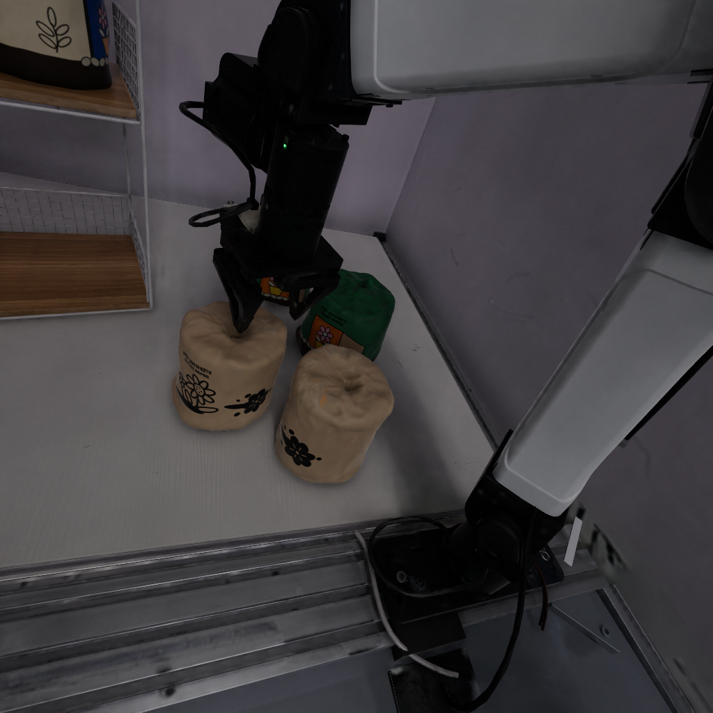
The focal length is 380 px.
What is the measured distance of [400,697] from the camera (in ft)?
1.040

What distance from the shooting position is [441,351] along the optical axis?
0.741 metres

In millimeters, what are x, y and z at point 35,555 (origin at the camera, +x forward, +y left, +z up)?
(314, 263, -164)

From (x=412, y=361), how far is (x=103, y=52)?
54.3 cm

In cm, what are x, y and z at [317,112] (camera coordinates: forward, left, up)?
(26.6, 2.7, 16.9)

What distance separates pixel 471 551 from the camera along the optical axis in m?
0.345

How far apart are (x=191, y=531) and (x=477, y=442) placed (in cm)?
38.5

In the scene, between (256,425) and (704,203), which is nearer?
(704,203)

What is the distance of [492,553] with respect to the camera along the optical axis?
0.303 meters

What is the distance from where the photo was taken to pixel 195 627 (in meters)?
0.308

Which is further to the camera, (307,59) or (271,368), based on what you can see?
(271,368)

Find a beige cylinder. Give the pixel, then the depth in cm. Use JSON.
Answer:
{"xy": [212, 395], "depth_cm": 39.4}

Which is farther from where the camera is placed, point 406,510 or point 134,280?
point 134,280

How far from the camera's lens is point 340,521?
0.410 metres

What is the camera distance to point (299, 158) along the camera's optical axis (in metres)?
0.284

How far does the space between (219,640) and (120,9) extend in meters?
0.631

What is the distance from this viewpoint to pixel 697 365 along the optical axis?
21.4 cm

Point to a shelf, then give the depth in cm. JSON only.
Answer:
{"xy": [59, 273], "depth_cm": 53.6}

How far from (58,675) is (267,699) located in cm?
14.6
